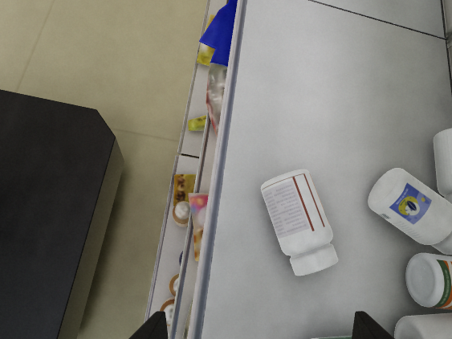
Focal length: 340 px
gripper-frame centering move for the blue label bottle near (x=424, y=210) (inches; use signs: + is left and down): (-6.1, 2.4)
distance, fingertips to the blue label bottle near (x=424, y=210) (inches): 9.7
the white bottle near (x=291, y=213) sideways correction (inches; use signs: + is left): -1.2
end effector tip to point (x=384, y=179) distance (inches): 10.4
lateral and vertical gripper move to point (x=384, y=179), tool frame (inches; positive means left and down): (-5.2, 1.9)
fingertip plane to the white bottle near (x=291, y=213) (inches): 6.3
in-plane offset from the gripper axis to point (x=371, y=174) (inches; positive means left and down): (-4.9, 2.1)
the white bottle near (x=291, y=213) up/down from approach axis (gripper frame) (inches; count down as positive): 2.0
